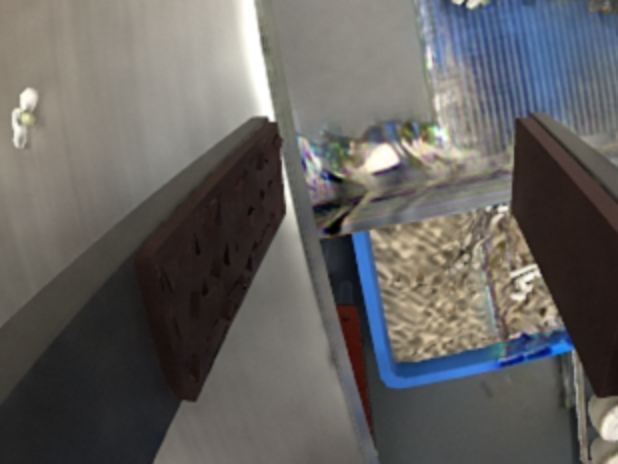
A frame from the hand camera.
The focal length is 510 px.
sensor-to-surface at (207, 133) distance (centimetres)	22.5
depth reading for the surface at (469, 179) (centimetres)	38.4
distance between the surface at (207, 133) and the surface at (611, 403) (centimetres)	108.9
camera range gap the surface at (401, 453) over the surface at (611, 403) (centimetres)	15.7
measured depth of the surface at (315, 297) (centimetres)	23.9
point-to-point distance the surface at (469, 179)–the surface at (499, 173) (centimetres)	2.5
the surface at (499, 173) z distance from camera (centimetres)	37.9
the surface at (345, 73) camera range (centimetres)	38.9
